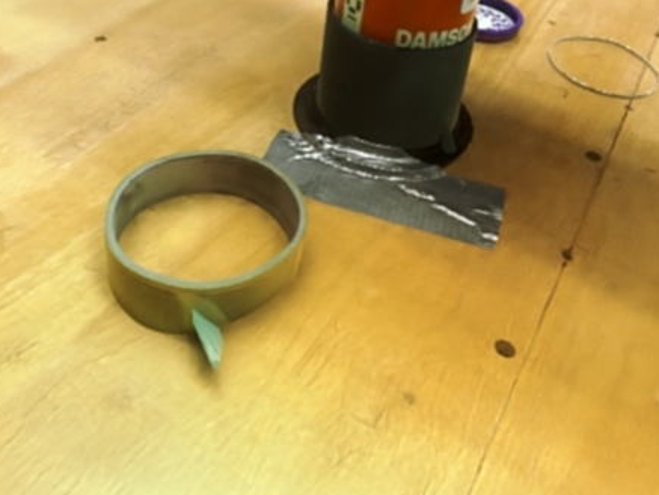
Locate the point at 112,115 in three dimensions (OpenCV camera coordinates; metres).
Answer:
(-0.117, -0.072, 0.342)

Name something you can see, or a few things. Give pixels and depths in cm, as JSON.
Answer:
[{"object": "dark holder", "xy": [394, 104], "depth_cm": 31.4}, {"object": "tape roll", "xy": [184, 305], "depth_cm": 24.1}]

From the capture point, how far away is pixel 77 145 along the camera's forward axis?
12.71 inches

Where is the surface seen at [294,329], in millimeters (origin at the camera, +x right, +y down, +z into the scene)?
(-14, 32, 261)

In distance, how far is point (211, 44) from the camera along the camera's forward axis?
0.402 metres

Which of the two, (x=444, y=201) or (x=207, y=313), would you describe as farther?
(x=444, y=201)

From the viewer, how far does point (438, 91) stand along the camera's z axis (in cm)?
31.3

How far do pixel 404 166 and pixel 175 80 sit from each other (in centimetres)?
14.7

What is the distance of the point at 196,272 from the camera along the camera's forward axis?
0.905 ft

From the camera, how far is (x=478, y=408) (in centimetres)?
24.6

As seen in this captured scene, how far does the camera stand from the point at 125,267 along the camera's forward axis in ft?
0.789

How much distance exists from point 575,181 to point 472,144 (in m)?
0.060

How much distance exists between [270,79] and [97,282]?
17.5 centimetres

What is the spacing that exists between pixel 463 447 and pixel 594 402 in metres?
0.060

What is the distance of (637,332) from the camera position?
0.912 feet

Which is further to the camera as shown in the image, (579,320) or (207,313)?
(579,320)

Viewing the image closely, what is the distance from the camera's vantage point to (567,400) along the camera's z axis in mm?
252

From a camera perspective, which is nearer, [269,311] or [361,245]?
[269,311]
